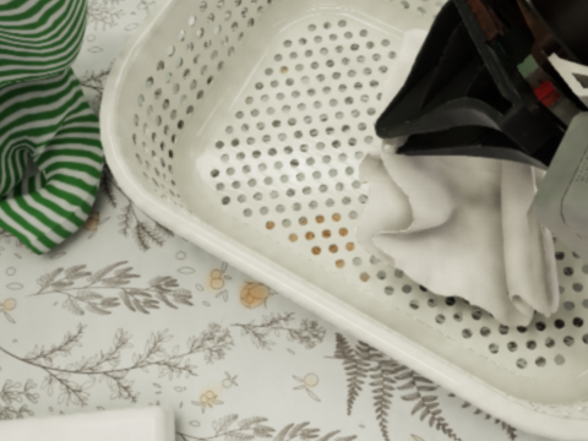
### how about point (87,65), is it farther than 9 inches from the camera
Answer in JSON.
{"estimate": true}

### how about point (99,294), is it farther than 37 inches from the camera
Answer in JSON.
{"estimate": false}

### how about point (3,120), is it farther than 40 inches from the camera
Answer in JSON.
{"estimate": false}

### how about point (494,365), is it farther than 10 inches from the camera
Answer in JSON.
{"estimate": true}

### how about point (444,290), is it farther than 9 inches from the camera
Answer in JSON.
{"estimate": true}

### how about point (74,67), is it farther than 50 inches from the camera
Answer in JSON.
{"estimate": false}

